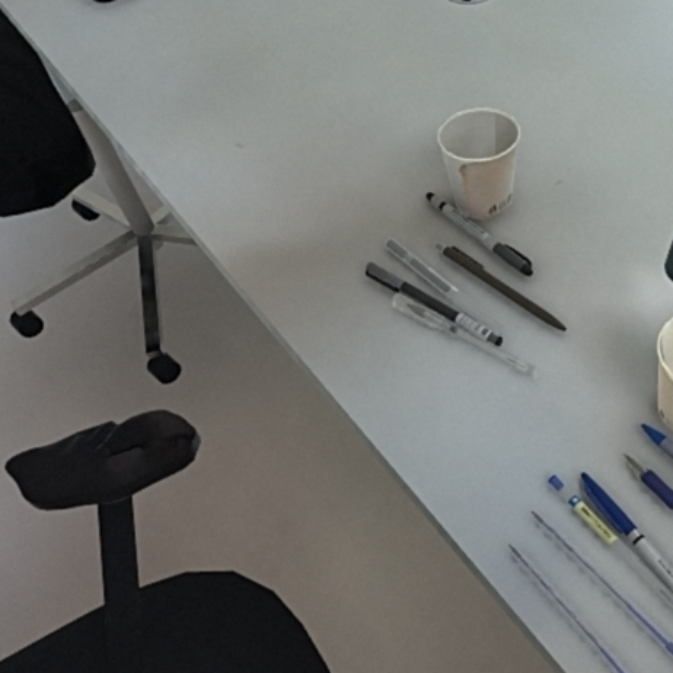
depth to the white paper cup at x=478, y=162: 65 centimeters.
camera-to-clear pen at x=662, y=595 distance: 45 centimeters.
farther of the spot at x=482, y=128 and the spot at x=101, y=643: The spot at x=101, y=643.
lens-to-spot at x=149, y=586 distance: 88 centimeters.
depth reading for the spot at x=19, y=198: 124 centimeters.
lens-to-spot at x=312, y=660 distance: 78 centimeters.
